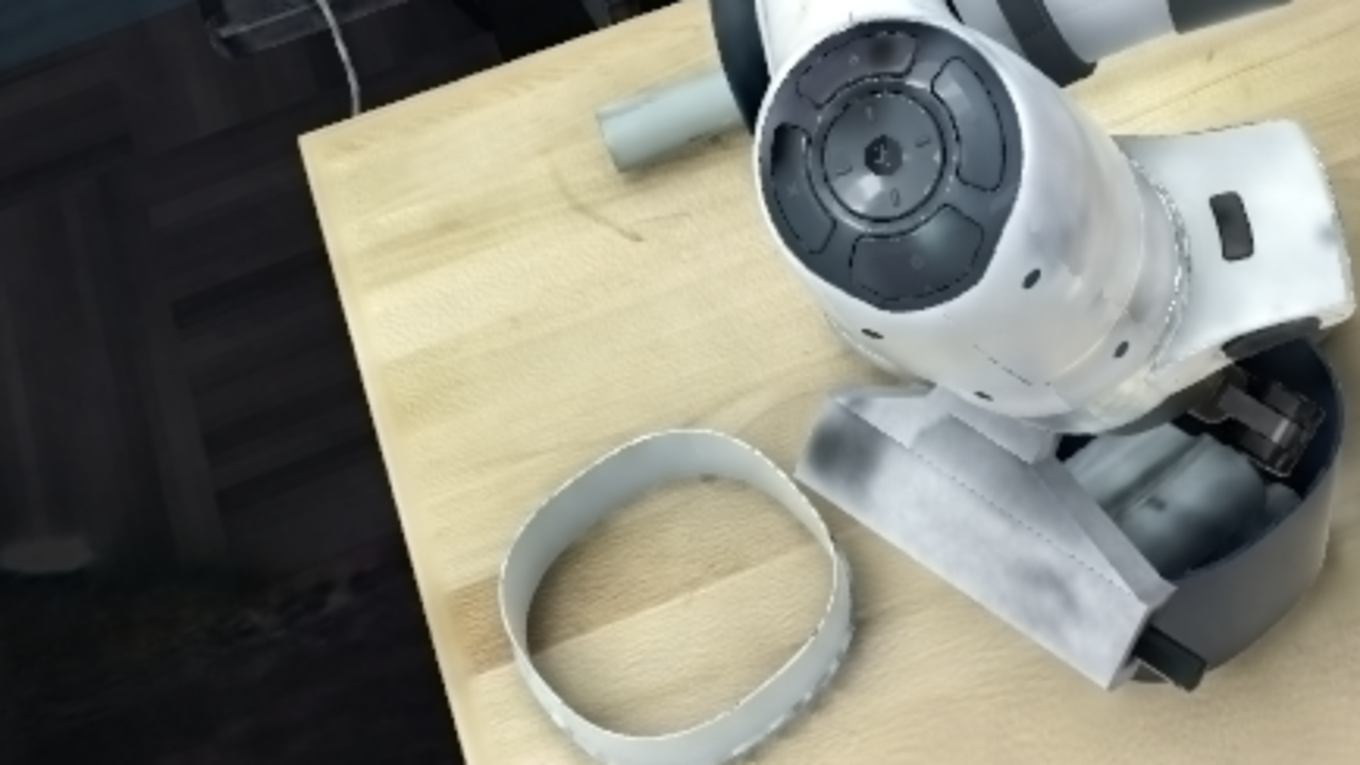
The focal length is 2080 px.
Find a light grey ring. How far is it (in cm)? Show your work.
Location: (578, 506)
Opposite edges: (542, 704), (811, 502)
Apparent span = √((811 - 542)² + (704 - 502)²) = 336 px
Actual span ≈ 13.5 cm
Distance from the camera = focal length × actual span / apparent span = 2080 × 13.5 / 336 = 83.6 cm
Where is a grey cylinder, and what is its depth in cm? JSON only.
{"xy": [665, 123], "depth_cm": 97.4}
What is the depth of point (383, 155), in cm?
101.4
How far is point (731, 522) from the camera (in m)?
0.882
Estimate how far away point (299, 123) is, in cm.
219.2
